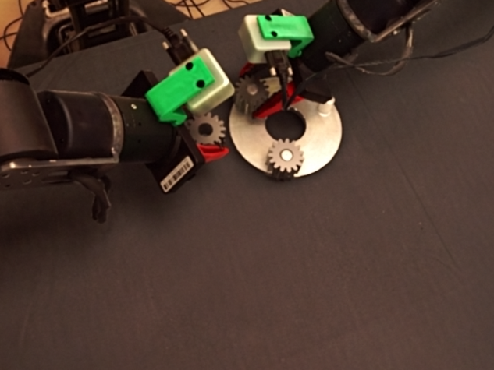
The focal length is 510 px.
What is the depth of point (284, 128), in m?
0.628
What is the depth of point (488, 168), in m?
0.627
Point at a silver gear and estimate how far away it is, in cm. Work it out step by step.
Position in the image: (272, 158)
Edges: (276, 174), (293, 140)
Span in the image = sqrt((293 - 276)^2 + (174 - 140)^2) = 38 px
Actual span ≈ 4.4 cm
Depth = focal length * actual span / span in the image = 510 * 4.4 / 38 = 59.1 cm
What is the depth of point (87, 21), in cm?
109.9
